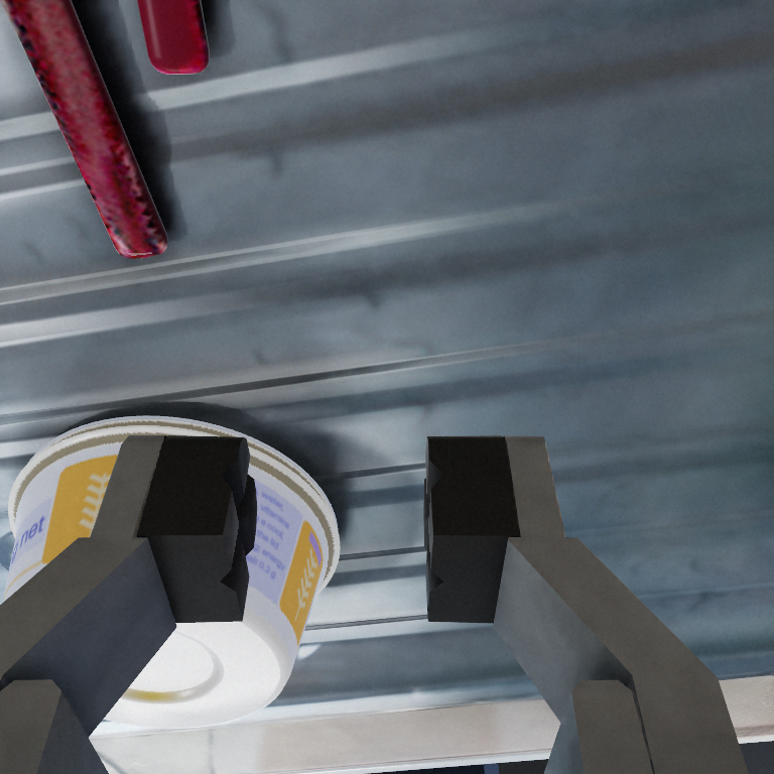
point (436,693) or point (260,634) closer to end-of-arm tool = Point (260,634)
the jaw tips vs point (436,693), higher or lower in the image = Higher
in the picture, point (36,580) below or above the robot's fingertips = Below
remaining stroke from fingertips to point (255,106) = 4.1 inches
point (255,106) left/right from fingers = 0.9 inches to the left
